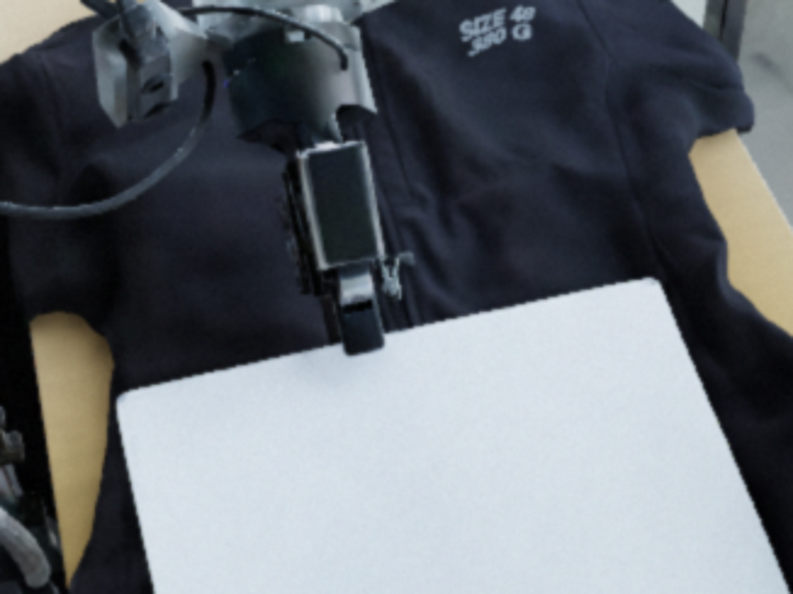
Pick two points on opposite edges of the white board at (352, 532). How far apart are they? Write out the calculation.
Physical size: about 29.9 cm
Endpoints: (153, 588), (722, 430)
Size in pixels = sqrt((722 - 153)^2 + (588 - 430)^2) = 591 px
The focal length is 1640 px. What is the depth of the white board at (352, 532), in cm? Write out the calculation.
Depth = focal length * physical size / size in pixels = 1640 * 29.9 / 591 = 83.0 cm
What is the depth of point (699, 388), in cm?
87.7
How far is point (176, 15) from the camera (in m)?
0.806
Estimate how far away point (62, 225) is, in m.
0.950
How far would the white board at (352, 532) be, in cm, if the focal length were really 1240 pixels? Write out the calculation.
Depth = focal length * physical size / size in pixels = 1240 * 29.9 / 591 = 62.7 cm
